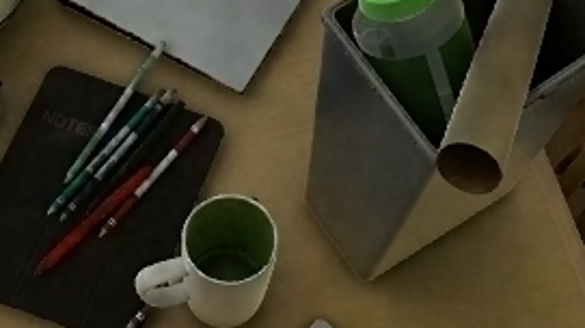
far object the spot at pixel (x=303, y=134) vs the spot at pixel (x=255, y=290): The spot at pixel (x=303, y=134)
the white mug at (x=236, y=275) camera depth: 121cm
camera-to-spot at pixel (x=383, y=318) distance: 121cm
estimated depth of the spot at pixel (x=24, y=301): 117cm
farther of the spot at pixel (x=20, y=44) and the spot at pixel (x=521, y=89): The spot at pixel (x=20, y=44)
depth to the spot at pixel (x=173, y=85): 129cm
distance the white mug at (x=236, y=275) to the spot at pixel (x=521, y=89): 42cm
